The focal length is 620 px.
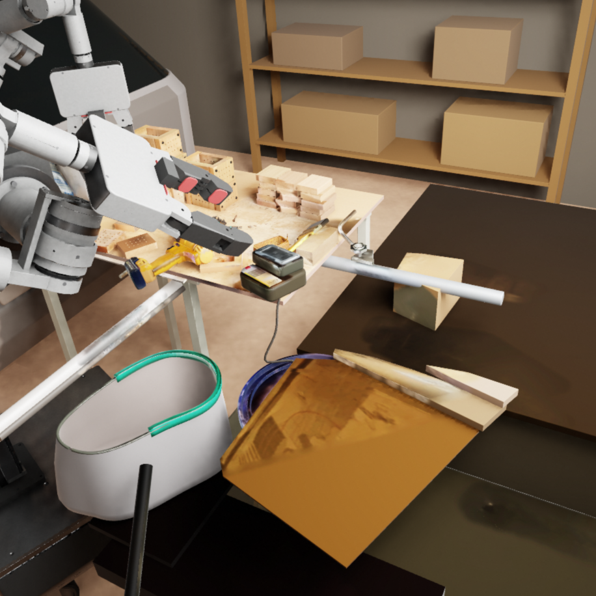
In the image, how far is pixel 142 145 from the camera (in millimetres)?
1018

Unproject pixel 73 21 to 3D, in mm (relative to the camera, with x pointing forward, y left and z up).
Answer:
(1486, 532, 657)

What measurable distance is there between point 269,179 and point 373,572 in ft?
3.498

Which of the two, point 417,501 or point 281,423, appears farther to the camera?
point 417,501

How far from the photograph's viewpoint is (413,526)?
138.5 cm

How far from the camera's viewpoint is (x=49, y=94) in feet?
7.191

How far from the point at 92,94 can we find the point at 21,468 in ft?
3.164

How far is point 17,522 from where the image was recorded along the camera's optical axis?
1.543 metres

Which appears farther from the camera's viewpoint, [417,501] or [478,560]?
[417,501]

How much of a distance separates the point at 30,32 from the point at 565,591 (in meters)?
2.363

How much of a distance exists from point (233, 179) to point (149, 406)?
71.6cm

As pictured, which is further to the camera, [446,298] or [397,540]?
[446,298]

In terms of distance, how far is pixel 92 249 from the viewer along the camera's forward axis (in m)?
1.056

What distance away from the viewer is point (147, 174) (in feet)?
3.196

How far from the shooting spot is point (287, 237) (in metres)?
1.614

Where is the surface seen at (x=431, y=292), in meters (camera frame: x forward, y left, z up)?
(1.500, -0.321, 0.014)

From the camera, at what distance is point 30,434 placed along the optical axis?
178.7cm

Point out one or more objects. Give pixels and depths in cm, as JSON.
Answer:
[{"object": "pale wooden board", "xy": [480, 410], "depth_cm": 122.9}, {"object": "wood block", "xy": [420, 307], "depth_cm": 154.8}, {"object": "green rimmed bucket", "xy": [99, 461], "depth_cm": 124.8}, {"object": "flat brown sheet", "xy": [313, 430], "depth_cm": 123.9}]
